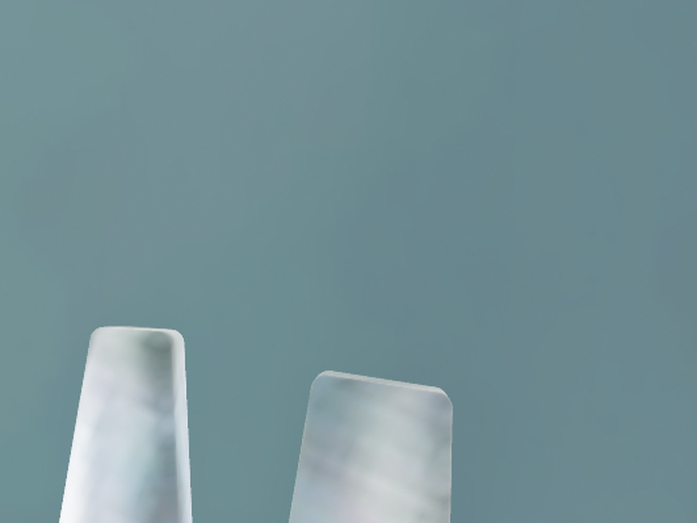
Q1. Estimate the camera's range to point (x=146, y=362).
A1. 8.9 cm

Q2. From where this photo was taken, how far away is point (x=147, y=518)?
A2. 8.9 cm

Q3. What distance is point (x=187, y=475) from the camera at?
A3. 9.4 cm

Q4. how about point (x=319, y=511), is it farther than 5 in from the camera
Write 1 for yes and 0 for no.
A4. 0

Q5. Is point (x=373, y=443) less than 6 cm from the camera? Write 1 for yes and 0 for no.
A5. 0

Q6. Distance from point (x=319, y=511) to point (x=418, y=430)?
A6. 0.9 cm

